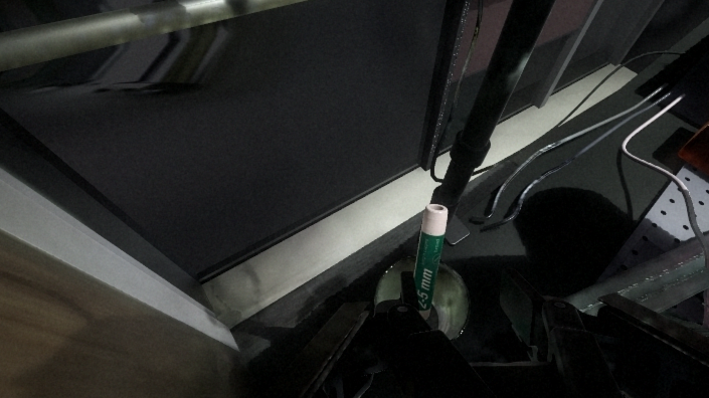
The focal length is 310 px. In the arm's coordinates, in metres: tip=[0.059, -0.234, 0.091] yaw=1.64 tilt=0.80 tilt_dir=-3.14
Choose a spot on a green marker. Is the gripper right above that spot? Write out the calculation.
Green marker: pixel (425, 280)
Spot straight below the gripper: (424, 329)
Error right in the picture ≈ -0.007 m
Error up in the picture ≈ 0.021 m
Picture right, in the arm's axes = (cos(yaw), sin(yaw)) = (cos(1.64), sin(1.64)) = (-0.069, 0.998)
Picture up, in the arm's axes = (-sin(yaw), cos(yaw)) = (-0.998, -0.069)
Move = error right * picture right + error up * picture up = -0.007 * (-0.069, 0.998) + 0.021 * (-0.998, -0.069) = (-0.020, -0.008) m
Goal = tip + move = (0.059, -0.234) + (-0.020, -0.008) = (0.039, -0.242) m
Distance to move = sqrt((-0.020)^2 + (-0.008)^2) = 0.022 m
Lined up (within 0.02 m)? 0.022 >= 0.02, so no
